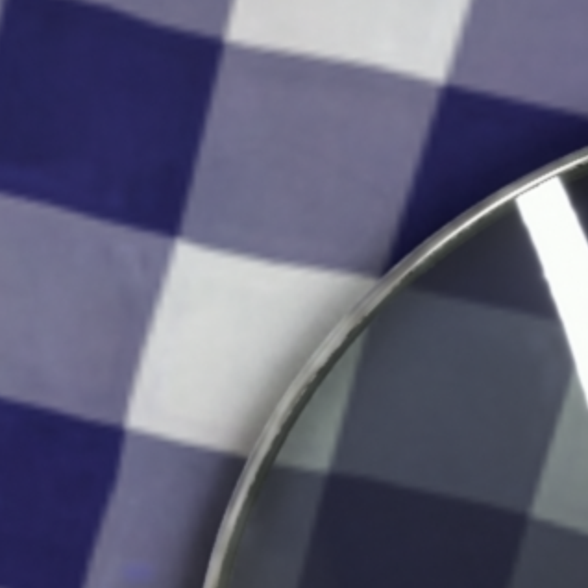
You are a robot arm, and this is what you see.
- distance from camera to point column 100, row 348: 0.25 m
- point column 98, row 134 depth: 0.25 m
- camera-to-point column 261, row 428 distance: 0.26 m
